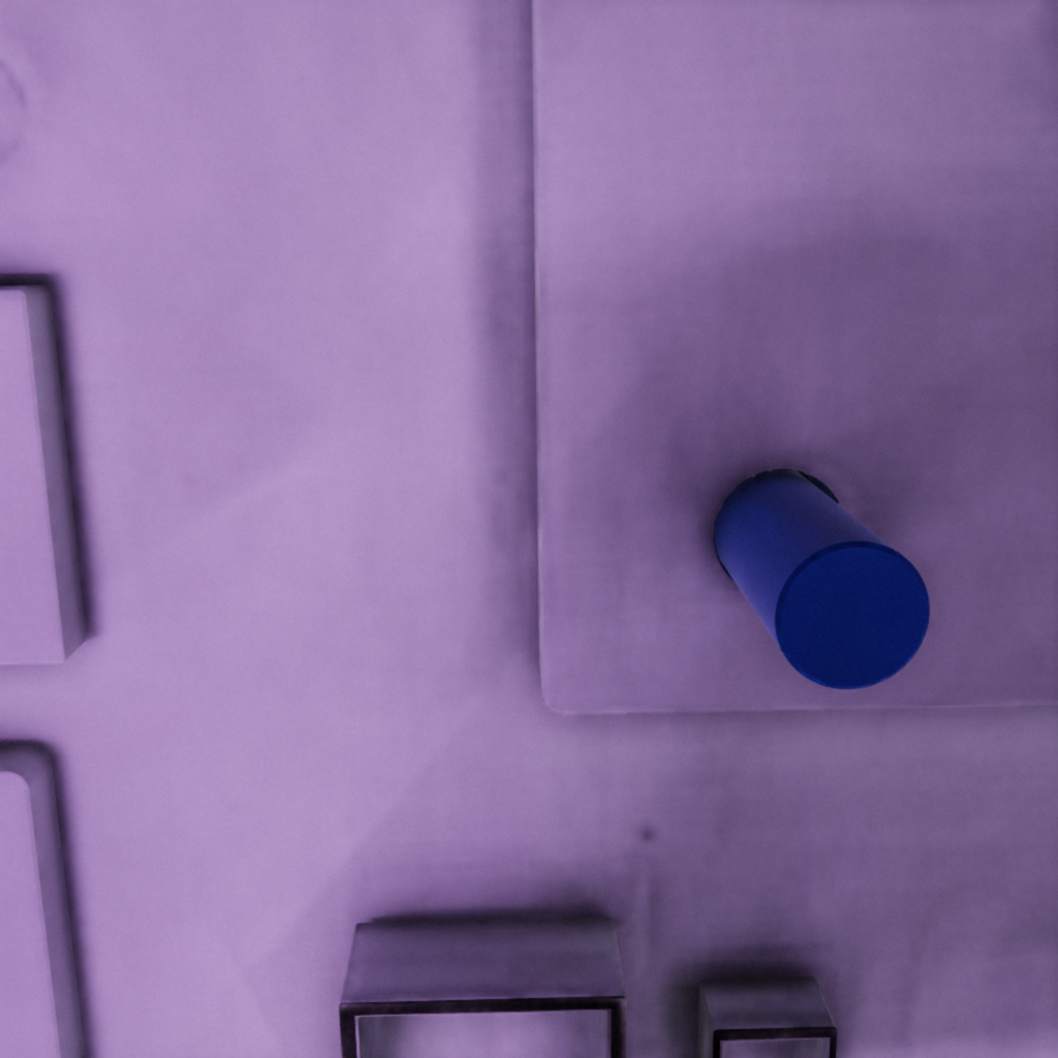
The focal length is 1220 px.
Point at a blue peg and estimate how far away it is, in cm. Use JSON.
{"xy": [823, 616], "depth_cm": 12.5}
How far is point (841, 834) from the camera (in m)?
0.184
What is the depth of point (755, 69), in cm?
14.6
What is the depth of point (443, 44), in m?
0.157
